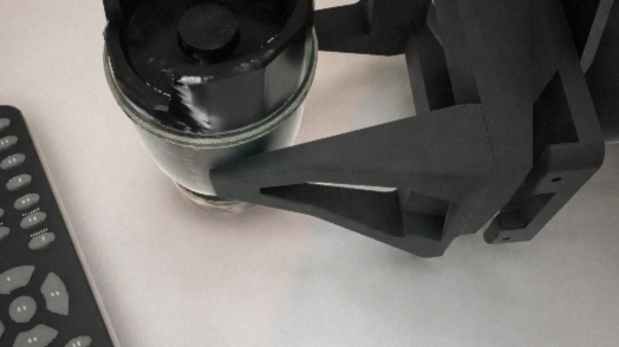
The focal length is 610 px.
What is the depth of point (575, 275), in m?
0.229
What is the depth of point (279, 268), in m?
0.232
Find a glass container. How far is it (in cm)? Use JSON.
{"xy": [229, 82], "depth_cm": 14.6}
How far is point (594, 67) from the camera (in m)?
0.167
